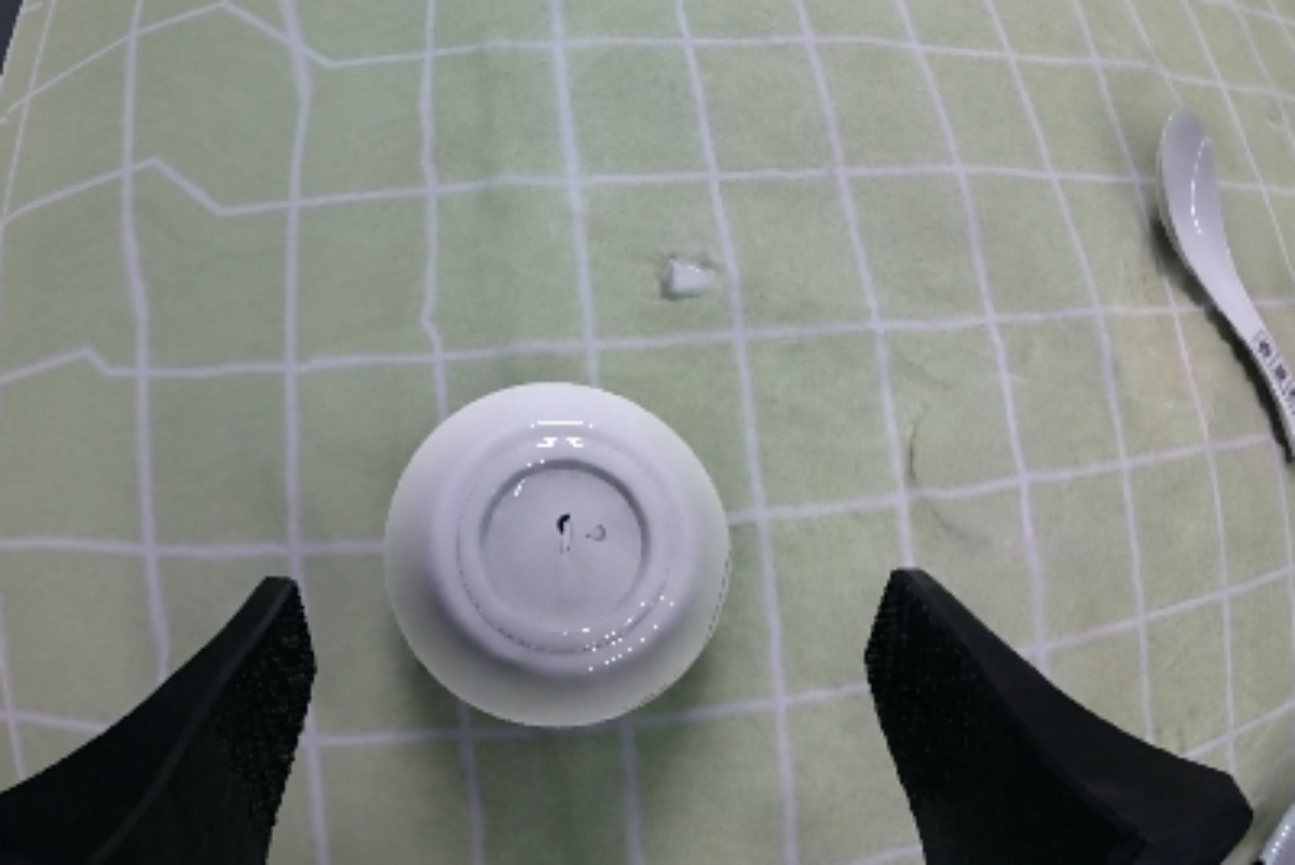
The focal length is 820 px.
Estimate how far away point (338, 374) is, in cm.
20.6
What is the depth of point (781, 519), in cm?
19.9
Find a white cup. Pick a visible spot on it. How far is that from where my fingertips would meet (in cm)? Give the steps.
Where the fingertips would meet: pixel (596, 625), depth ≈ 13.1 cm
White cup: pixel (535, 542), depth ≈ 12.5 cm
Ahead = object depth − fingertip depth = 12.5 − 13.1 = -0.6 cm
Right of the fingertips ≈ -1.0 cm
Down from the fingertips ≈ -1.5 cm
Straight-line distance = √(ahead² + right² + down²) = √((-0.6)² + (-1.0)² + (-1.5)²) = 1.9 cm
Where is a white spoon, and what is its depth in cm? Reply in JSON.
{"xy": [1189, 234], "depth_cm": 22.3}
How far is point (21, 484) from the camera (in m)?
0.196
